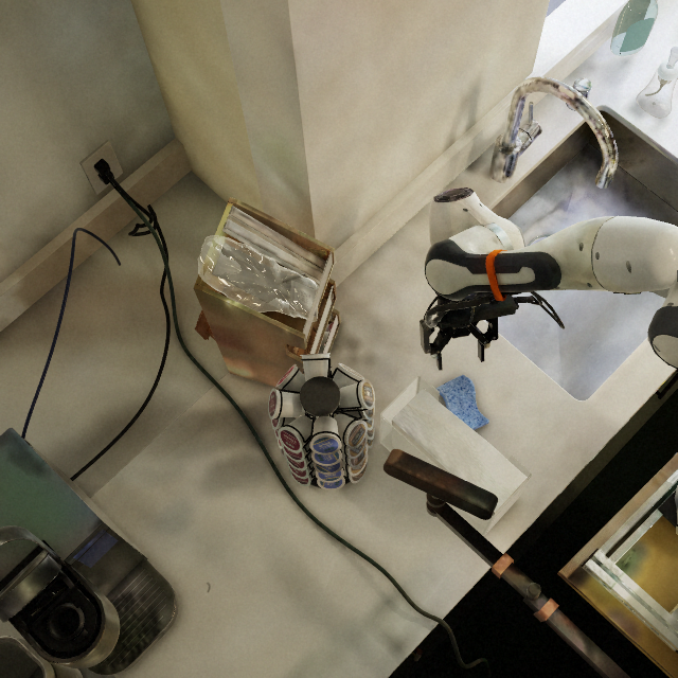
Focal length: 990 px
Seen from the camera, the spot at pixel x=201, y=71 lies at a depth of 165 centimetres.
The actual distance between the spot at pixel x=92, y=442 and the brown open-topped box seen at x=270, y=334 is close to 48 centimetres.
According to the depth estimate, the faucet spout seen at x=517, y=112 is 188 centimetres from the camera.
